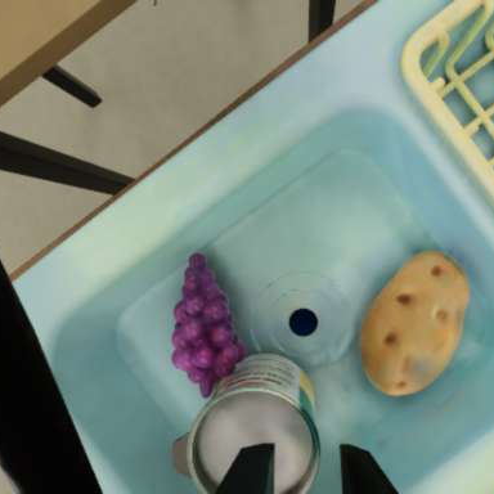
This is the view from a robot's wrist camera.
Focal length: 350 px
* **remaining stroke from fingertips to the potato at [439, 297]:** 0.027 metres
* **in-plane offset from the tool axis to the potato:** right by 0.069 metres, up by 0.073 metres
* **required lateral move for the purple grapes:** left
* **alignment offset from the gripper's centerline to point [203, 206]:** left by 0.048 metres, up by 0.119 metres
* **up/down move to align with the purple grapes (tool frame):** up by 0.052 metres
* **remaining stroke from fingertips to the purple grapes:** 0.027 metres
